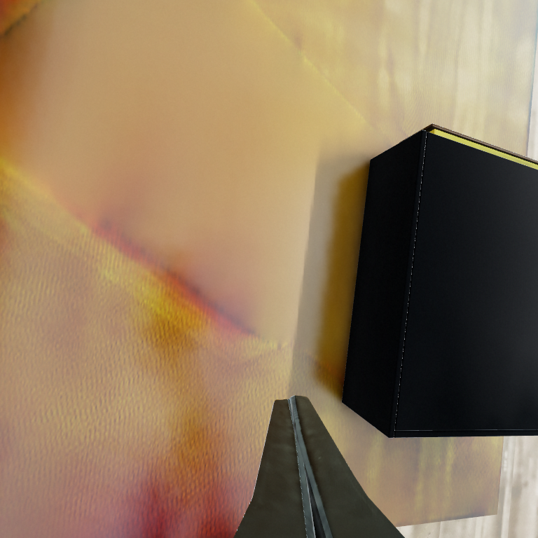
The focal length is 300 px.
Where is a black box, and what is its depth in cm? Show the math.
Pixel: (499, 307)
Edges: (455, 437), (477, 139)
Size in pixels = √((477 − 455)² + (437 − 139)²) = 299 px
True size ≈ 25.5 cm
Depth = focal length × true size ÷ size in pixels = 300 × 25.5 ÷ 299 = 25.6 cm
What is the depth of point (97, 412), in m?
0.232
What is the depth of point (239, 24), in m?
0.270
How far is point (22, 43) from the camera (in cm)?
22.2
